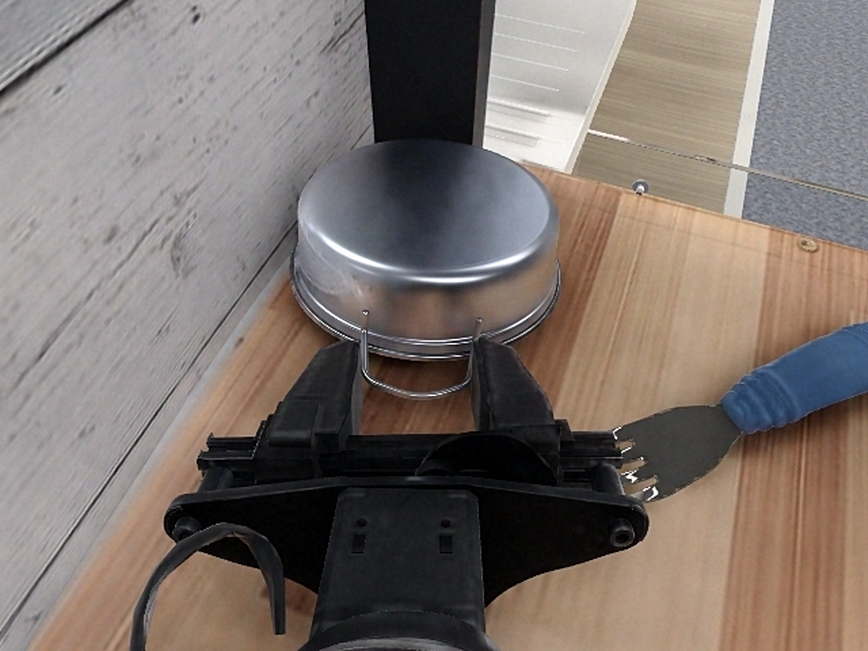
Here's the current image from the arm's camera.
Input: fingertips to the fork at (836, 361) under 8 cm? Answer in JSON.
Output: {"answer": false}
